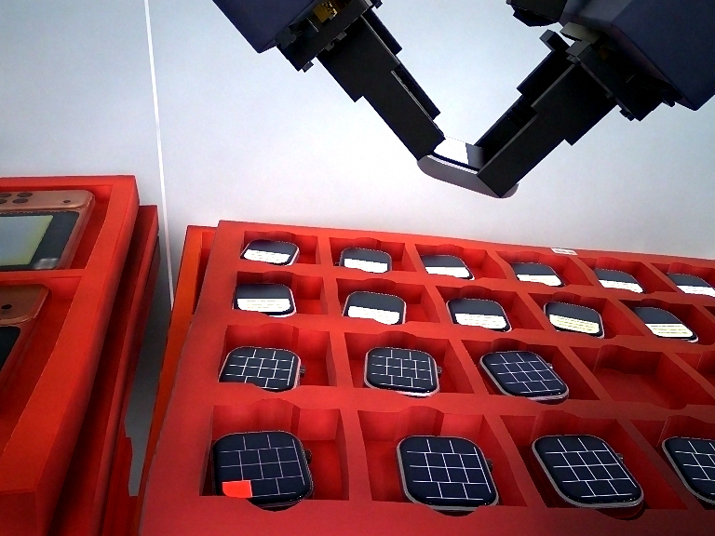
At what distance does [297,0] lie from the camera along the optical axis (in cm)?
23.5

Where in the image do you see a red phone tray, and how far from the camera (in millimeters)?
[55, 359], 296 millimeters

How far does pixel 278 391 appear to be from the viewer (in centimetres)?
33.6

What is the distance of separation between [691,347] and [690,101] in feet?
0.83

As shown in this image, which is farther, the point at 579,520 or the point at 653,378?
the point at 653,378

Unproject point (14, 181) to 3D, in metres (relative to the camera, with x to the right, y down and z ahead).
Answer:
(-0.280, -0.070, 0.540)

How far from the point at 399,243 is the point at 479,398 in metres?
0.23

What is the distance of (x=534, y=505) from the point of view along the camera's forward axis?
0.27 m

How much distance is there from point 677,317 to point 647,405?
0.603 ft

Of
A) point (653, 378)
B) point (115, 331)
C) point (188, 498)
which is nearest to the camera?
point (188, 498)

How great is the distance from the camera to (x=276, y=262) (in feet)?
1.63

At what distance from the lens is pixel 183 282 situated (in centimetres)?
48.8

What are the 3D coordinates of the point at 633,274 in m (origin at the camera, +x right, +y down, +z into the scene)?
(0.249, 0.006, 0.596)

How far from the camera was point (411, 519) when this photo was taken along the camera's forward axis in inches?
10.05

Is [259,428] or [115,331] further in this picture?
[115,331]

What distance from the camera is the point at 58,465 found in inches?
9.91

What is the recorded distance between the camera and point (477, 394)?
349 millimetres

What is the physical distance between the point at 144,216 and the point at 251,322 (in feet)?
0.69
